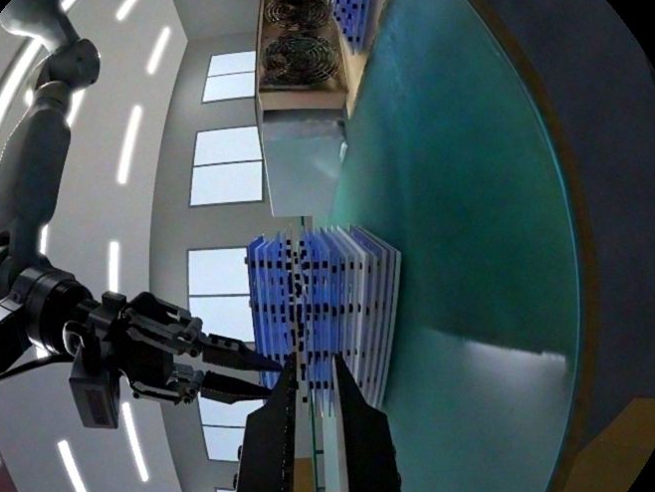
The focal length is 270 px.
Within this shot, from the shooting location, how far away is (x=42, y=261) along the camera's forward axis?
0.180 metres

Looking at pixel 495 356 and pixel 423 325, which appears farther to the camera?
pixel 423 325

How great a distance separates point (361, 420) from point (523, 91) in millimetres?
126

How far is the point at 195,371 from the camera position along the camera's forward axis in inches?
7.47

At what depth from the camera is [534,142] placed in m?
0.073

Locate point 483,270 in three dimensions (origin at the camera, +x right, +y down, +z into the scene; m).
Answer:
(0.072, 0.010, 0.110)

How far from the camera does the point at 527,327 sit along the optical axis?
8.1cm

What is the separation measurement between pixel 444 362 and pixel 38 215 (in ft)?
1.260

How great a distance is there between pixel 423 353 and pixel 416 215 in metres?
0.094

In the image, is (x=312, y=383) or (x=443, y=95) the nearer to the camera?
(x=443, y=95)

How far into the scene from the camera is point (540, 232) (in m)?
0.076

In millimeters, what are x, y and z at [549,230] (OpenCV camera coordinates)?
(76, -6, 71)

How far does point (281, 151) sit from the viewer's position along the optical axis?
386mm

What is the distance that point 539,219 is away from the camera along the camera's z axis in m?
0.076

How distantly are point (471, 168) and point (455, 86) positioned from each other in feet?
0.150

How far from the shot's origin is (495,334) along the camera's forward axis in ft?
0.326

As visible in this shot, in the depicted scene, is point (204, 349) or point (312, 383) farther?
point (312, 383)
